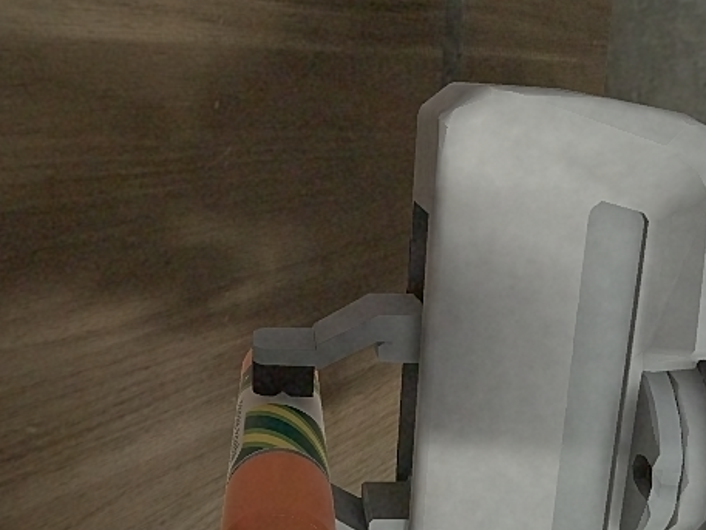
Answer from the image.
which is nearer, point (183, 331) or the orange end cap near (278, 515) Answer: The orange end cap near (278, 515) is the nearer one.
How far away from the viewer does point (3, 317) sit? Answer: It's roughly 250 mm from the lens.
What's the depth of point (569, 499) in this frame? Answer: It's about 218 mm away.
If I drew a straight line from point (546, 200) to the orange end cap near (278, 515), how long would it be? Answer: That's roughly 101 mm.
